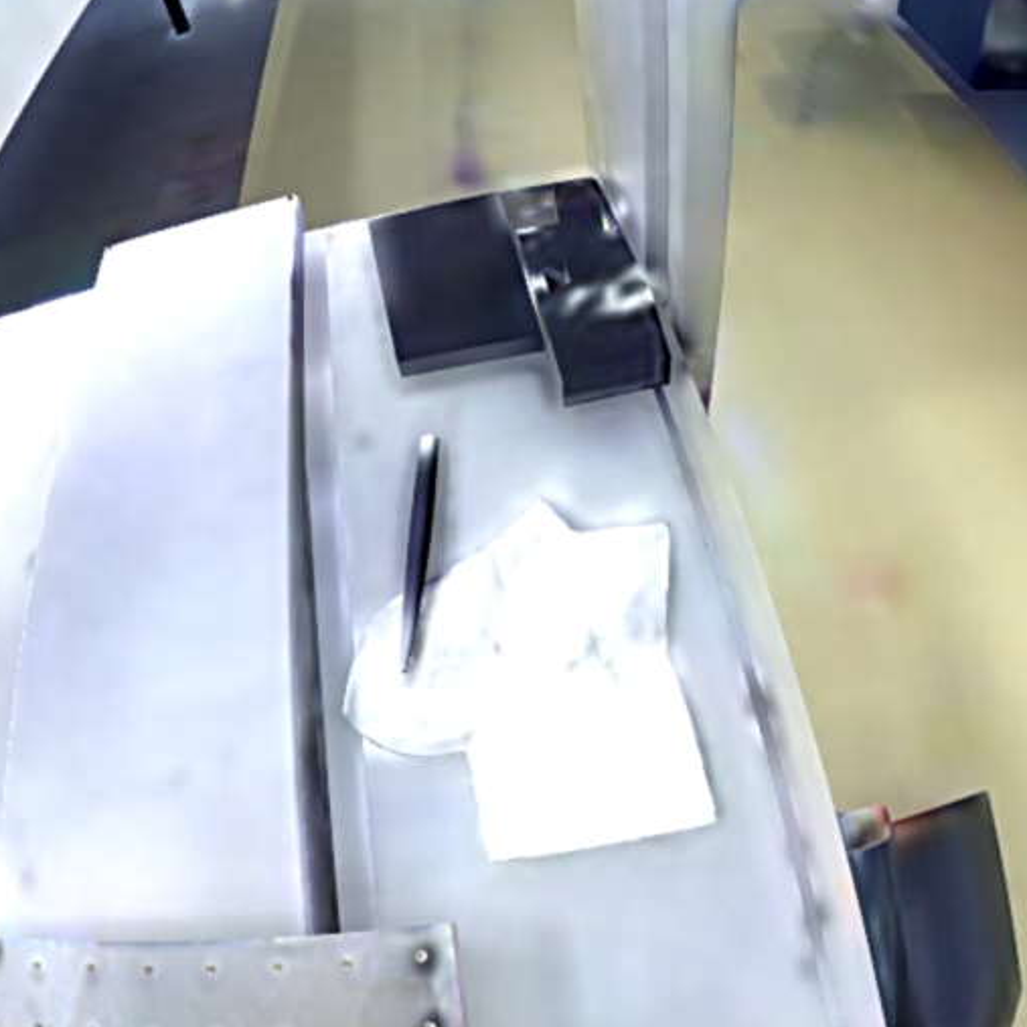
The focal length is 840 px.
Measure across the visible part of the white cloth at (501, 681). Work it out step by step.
Actual span ~ 10.8 cm
Edge pixels: (344, 707), (665, 656)
Apparent span = sqrt((665 - 344)**2 + (707 - 656)**2) = 325 px
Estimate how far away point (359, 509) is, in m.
0.321
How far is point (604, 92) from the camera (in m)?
0.325
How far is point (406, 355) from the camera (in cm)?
34.6
